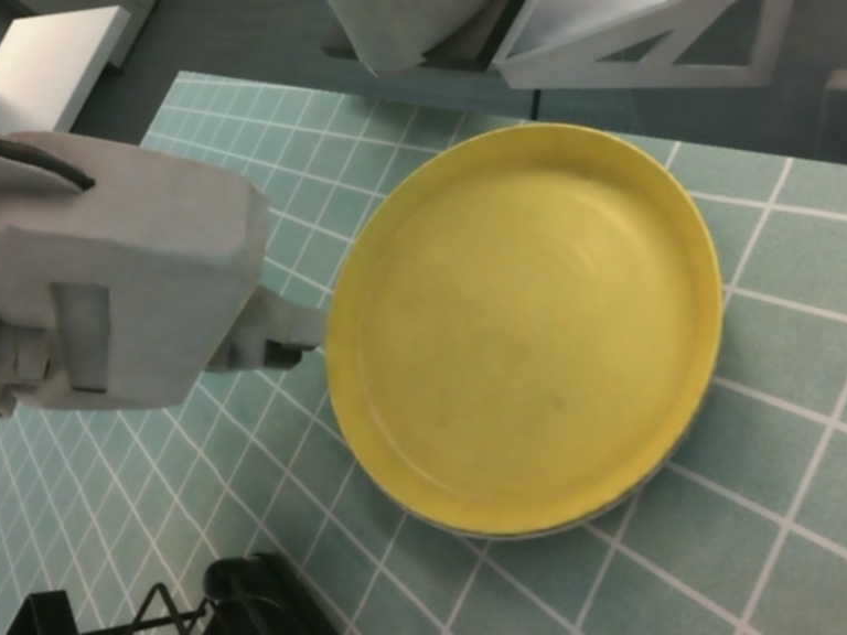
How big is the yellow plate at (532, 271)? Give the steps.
Physical size ≈ 18.6 cm
Edges: (373, 479), (674, 178)
Apparent size = √((674 - 373)² + (479 - 178)²) = 426 px
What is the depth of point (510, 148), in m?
0.246
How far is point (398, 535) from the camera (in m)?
0.264
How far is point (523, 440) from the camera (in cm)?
21.3
